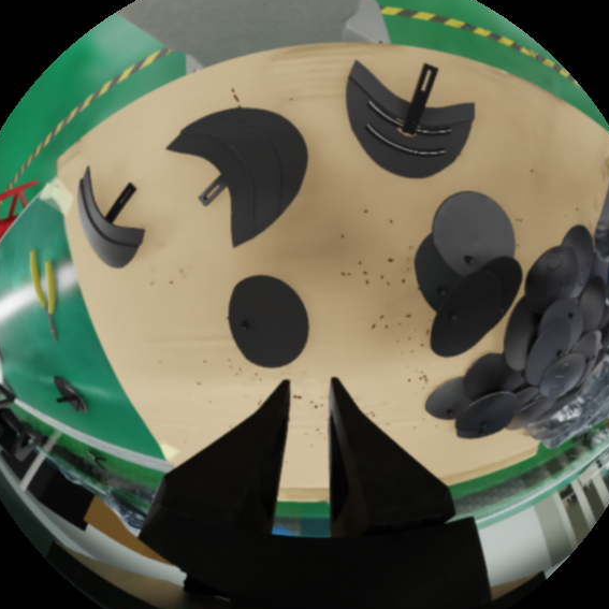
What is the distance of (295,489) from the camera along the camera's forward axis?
250mm

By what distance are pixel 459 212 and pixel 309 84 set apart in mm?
113

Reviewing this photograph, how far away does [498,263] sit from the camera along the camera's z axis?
0.125m

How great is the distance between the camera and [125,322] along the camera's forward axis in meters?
0.176

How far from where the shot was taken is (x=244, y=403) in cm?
20.3

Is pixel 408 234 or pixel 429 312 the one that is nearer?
pixel 408 234

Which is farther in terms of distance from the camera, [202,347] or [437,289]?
[202,347]

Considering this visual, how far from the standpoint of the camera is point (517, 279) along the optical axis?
0.129 metres

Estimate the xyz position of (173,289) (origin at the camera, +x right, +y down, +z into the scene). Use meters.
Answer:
(-0.094, -0.011, 0.159)

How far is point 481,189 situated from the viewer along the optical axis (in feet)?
0.376

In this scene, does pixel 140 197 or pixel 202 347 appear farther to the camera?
pixel 202 347

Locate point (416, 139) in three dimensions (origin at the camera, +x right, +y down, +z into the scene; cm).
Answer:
(6.3, -9.4, 10.8)

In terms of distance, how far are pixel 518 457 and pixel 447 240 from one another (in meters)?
0.355

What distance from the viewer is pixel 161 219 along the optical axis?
13.8 centimetres

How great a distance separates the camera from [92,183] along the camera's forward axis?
124 mm

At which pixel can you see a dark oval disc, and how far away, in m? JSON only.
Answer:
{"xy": [460, 321], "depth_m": 0.148}

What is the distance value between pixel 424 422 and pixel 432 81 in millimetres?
265

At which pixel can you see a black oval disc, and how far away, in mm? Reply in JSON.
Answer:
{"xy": [506, 266], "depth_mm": 126}

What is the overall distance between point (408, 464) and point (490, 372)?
179 mm
